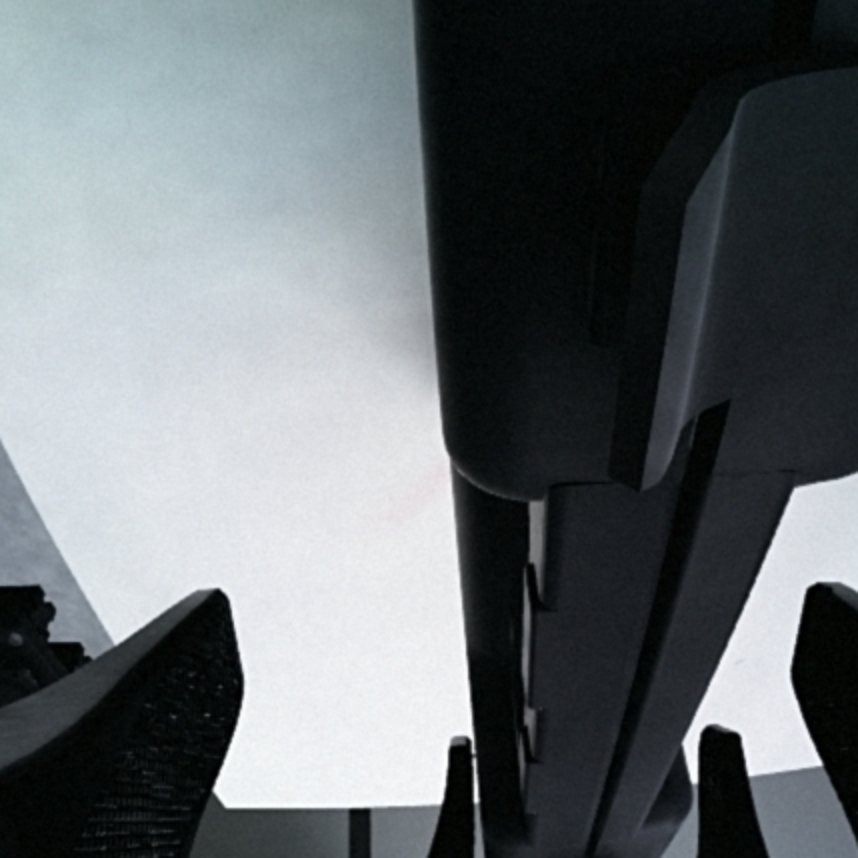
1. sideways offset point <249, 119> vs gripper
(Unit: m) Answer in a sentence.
Relative to the jaws, the side-to-side position of point <249, 119> is 0.091 meters to the left.
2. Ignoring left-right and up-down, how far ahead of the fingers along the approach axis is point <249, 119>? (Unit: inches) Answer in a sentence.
For the fingertips to be even with point <249, 119>, the arm must advance 7.0 inches.
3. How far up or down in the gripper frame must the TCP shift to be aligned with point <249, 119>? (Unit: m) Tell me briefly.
It's 0.096 meters up in the gripper's frame.
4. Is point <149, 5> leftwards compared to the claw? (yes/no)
Yes.
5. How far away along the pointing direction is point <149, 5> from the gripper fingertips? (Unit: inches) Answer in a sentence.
Only counting the approach direction, point <149, 5> is forward of the fingertip plane by 6.2 inches.
